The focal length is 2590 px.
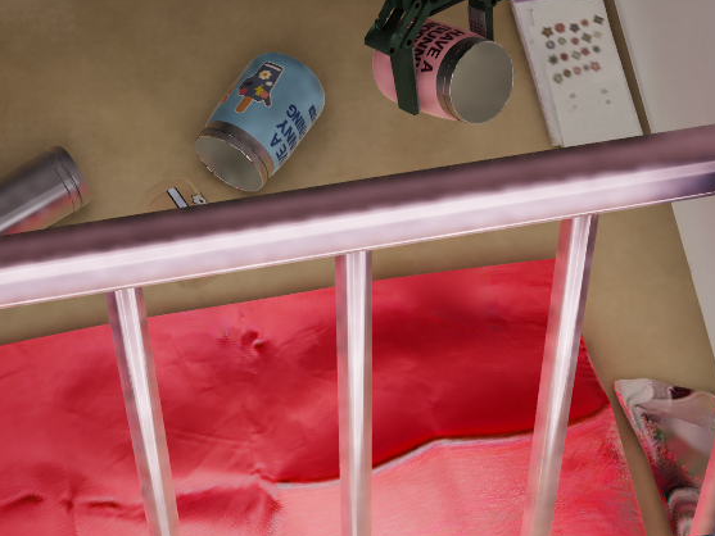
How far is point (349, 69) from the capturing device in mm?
2554

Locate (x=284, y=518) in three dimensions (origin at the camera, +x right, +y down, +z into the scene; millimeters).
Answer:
(-64, 220, 2267)

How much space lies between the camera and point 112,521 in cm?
228.3

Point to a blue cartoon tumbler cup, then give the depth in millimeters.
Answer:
(268,91), 2442 millimeters

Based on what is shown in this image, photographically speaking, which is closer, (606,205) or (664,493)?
(606,205)

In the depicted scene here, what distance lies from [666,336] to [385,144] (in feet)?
1.100

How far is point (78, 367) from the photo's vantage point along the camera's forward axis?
237.1 centimetres

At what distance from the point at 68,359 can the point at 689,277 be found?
0.586 m

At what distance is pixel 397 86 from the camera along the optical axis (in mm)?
2356

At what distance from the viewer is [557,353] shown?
1.617 meters

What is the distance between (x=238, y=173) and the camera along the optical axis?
248.9 cm

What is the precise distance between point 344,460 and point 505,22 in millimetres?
966

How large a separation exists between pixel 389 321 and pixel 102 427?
282mm

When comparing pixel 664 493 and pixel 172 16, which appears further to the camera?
pixel 172 16

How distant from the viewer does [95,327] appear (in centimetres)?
239.5

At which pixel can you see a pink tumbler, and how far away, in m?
(471, 72), 2.404 m

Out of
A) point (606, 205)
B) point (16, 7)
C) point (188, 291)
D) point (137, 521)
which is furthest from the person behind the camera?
point (16, 7)

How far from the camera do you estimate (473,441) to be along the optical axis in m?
2.297

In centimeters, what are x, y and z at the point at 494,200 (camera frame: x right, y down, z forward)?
(7.6, -3.7, 143.1)
